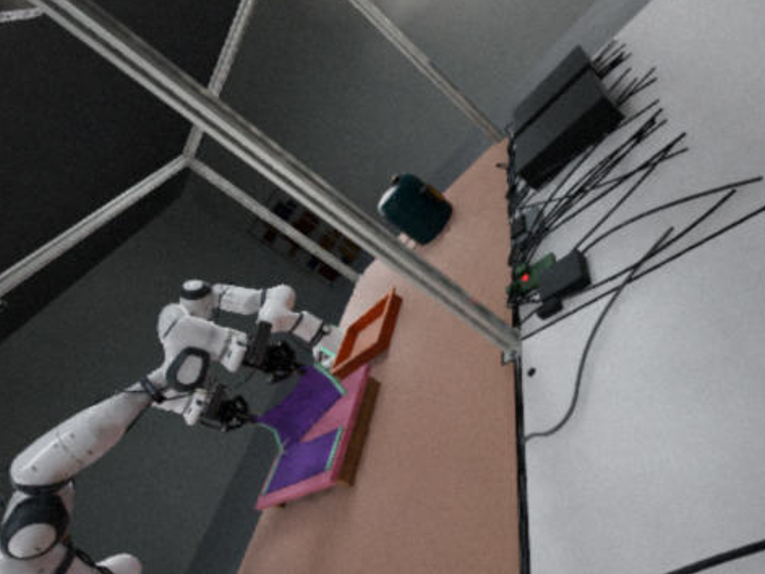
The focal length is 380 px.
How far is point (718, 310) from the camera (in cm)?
51.5
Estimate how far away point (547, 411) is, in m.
0.65
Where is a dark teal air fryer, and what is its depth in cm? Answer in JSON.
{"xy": [430, 209], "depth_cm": 155.3}
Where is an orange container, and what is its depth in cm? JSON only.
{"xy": [357, 344], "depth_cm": 164.5}
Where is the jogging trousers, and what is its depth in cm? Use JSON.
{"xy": [316, 388], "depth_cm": 117.5}
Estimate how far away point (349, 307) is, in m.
2.16
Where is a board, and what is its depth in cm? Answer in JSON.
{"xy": [346, 409], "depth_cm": 113.5}
